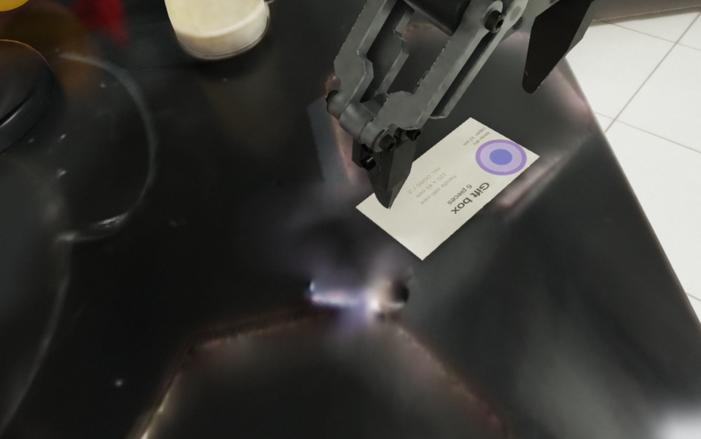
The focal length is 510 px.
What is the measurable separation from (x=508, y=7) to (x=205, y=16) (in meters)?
0.260

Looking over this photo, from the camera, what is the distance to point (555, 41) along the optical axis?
23.4cm

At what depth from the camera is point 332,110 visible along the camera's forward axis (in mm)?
164

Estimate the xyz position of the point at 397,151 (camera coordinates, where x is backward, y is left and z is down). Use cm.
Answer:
(-17.5, -1.6, -2.3)

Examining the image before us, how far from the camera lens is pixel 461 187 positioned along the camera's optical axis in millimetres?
269

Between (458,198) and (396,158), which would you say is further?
(458,198)

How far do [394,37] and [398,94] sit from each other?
0.081ft

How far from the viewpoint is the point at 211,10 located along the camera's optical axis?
0.344 meters

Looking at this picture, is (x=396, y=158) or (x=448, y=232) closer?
(x=396, y=158)

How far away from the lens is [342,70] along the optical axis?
0.162 meters

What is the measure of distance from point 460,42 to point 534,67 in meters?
0.130

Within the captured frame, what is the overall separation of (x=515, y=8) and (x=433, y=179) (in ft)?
0.446

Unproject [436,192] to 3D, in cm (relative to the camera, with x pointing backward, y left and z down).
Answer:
(-26.9, -4.6, -1.4)

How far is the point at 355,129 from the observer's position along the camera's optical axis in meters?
0.160

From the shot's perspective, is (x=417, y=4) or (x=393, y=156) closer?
(x=417, y=4)

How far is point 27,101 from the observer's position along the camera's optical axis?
1.127 feet

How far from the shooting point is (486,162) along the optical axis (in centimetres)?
27.8
